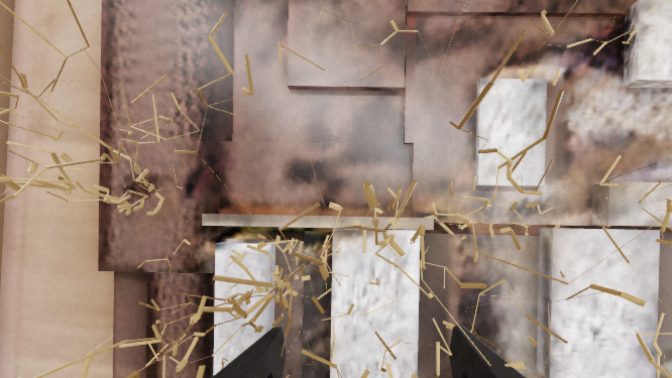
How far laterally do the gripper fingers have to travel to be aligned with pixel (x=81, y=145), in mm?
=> It comes to 181 millimeters left.
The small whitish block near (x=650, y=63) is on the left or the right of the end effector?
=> Confirmed: right.
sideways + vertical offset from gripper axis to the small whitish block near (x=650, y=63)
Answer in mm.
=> It's 134 millimeters right and 89 millimeters up in the gripper's frame.
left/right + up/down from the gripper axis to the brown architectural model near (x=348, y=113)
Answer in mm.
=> Move 11 millimeters left and 66 millimeters up.
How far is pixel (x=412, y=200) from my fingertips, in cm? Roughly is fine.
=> 8 centimeters away.
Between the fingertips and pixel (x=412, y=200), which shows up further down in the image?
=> In the image, the fingertips appear further down.
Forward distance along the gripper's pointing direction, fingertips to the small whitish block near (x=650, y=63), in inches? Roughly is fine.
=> That'd be 3 inches.
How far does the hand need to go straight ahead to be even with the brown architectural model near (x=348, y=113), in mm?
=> I'd say 90 millimeters.
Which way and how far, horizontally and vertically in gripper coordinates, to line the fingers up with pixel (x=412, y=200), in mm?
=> Aligning the claw with pixel (x=412, y=200) in the gripper frame takes 22 millimeters right and 26 millimeters up.
